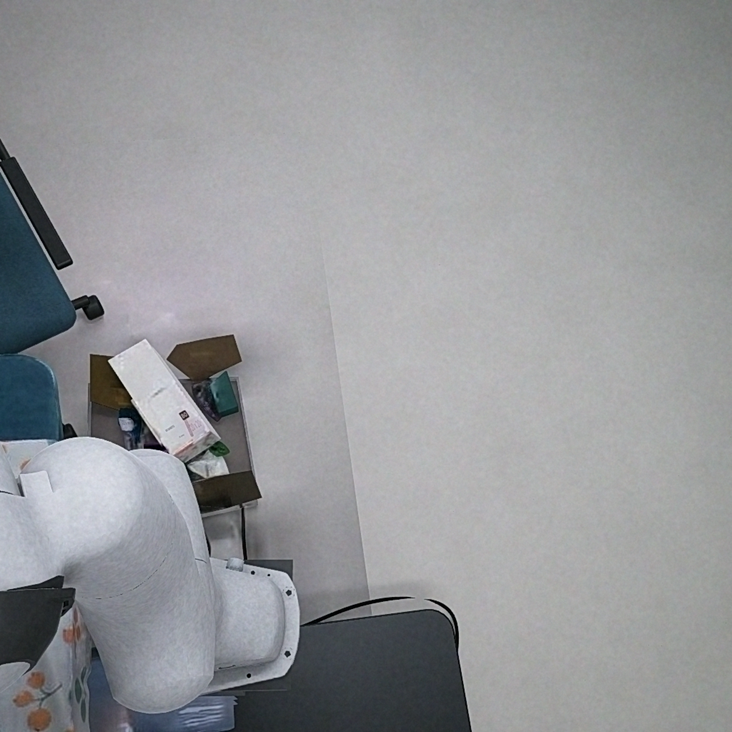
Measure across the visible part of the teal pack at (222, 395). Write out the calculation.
Actual size ≈ 8.3 cm
Opposite edges: (217, 378), (229, 414)
Size in pixels = √((229 − 217)² + (414 − 378)²) = 38 px
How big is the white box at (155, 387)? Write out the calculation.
Actual size ≈ 26.3 cm
Opposite edges: (129, 348), (199, 453)
Size in pixels = √((199 − 129)² + (453 − 348)²) = 126 px
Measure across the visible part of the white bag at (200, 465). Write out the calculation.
Actual size ≈ 7.2 cm
Opposite edges: (188, 468), (224, 461)
Size in pixels = √((224 − 188)² + (468 − 461)²) = 37 px
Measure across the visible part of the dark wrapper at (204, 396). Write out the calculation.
Actual size ≈ 9.2 cm
Opposite edges: (198, 383), (215, 420)
Size in pixels = √((215 − 198)² + (420 − 383)²) = 41 px
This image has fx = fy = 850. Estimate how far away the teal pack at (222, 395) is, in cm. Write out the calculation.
Distance from the camera = focal length × actual size ÷ size in pixels = 850 × 8.3 ÷ 38 = 185.7 cm
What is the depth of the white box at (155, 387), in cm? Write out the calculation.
Distance from the camera = focal length × actual size ÷ size in pixels = 850 × 26.3 ÷ 126 = 177.4 cm
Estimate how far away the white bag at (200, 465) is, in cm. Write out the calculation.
Distance from the camera = focal length × actual size ÷ size in pixels = 850 × 7.2 ÷ 37 = 165.4 cm
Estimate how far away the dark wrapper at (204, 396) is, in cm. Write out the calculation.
Distance from the camera = focal length × actual size ÷ size in pixels = 850 × 9.2 ÷ 41 = 190.7 cm
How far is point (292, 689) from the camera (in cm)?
165.2
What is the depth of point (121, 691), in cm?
76.7
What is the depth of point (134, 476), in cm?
59.3
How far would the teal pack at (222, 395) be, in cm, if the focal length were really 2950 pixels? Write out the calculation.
Distance from the camera = focal length × actual size ÷ size in pixels = 2950 × 8.3 ÷ 38 = 644.3 cm
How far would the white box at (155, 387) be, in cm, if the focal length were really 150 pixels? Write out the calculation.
Distance from the camera = focal length × actual size ÷ size in pixels = 150 × 26.3 ÷ 126 = 31.3 cm
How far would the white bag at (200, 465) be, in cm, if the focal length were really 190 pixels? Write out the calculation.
Distance from the camera = focal length × actual size ÷ size in pixels = 190 × 7.2 ÷ 37 = 37.0 cm
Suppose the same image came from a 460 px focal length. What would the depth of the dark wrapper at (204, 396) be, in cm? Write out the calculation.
Distance from the camera = focal length × actual size ÷ size in pixels = 460 × 9.2 ÷ 41 = 103.2 cm
